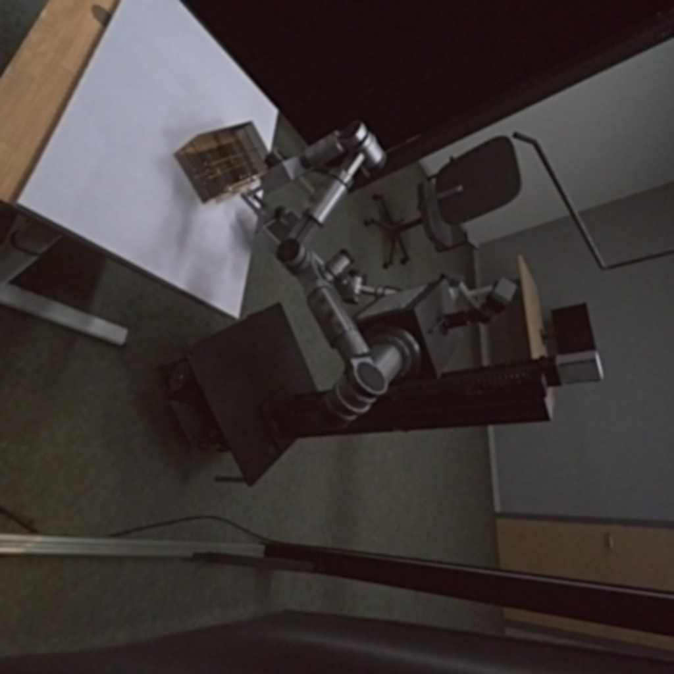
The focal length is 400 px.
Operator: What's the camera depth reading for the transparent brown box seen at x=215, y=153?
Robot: The transparent brown box seen at x=215, y=153 sits about 956 millimetres away.
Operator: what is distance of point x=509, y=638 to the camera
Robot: The depth is 1098 millimetres.
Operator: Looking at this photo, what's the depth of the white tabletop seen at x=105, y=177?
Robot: I'd say 829 millimetres.
